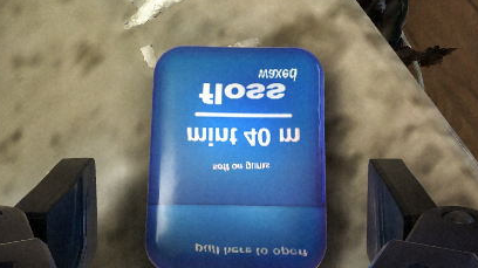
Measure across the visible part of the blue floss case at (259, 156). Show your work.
Physical size ≈ 3.9 cm
Endpoints: (149, 156), (324, 156)
Apparent size = 324 − 149 = 175 px
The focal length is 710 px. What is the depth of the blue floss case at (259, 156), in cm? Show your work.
Distance = focal length × physical size / apparent size = 710 × 3.9 / 175 = 15.8 cm
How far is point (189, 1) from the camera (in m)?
0.187
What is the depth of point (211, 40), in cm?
18.4
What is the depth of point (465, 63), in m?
1.071
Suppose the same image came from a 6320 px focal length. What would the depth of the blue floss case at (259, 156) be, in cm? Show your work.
Distance = focal length × physical size / apparent size = 6320 × 3.9 / 175 = 140.8 cm
